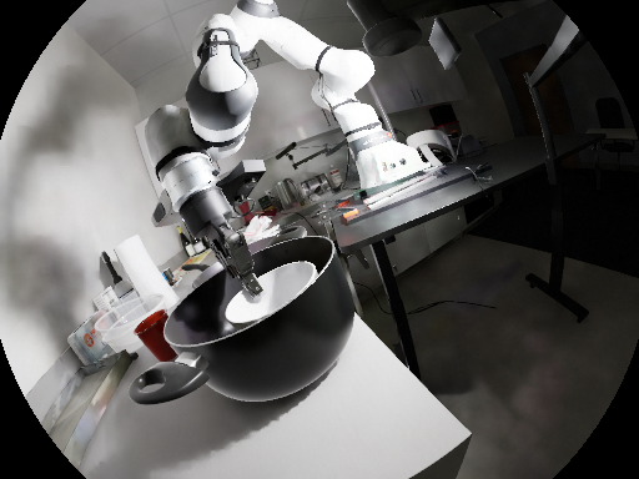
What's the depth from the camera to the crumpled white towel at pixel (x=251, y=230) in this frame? 1.106 m
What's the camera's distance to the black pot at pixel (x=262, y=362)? 0.172 m
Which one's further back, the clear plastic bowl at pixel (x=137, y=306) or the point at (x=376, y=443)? The clear plastic bowl at pixel (x=137, y=306)
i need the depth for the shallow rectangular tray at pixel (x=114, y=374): 0.290 m
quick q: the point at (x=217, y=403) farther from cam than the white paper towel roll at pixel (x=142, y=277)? No
